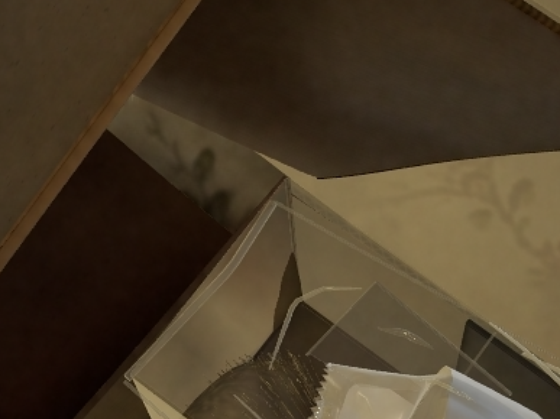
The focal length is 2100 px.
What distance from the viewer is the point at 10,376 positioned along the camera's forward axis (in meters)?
0.535

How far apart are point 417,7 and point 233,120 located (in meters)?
0.158

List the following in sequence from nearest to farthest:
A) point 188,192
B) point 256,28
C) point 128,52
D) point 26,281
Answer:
point 128,52 → point 256,28 → point 26,281 → point 188,192

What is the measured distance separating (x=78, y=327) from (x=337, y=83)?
0.139m

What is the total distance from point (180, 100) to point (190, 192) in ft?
0.224

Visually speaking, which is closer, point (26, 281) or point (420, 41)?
point (420, 41)

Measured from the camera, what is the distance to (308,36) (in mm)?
404

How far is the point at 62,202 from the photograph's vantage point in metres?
0.539

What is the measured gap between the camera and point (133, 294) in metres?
0.547

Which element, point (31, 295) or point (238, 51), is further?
point (31, 295)

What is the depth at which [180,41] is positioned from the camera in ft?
1.478

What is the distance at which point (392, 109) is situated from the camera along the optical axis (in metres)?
0.436

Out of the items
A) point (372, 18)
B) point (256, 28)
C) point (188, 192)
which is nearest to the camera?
point (372, 18)

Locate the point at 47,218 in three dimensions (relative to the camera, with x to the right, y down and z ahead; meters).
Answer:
(-0.060, 0.002, 0.537)

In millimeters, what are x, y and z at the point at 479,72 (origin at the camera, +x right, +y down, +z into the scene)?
(36, -25, 381)

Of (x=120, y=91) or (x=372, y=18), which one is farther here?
(x=372, y=18)

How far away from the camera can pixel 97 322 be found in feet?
1.783

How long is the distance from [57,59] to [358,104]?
0.571 feet

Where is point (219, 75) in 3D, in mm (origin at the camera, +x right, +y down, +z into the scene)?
(-14, -30, 468)

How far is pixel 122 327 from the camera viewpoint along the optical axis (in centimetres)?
54.6

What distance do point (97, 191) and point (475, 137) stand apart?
0.141 m

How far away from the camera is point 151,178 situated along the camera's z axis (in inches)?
21.58

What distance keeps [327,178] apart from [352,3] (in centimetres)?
16.9
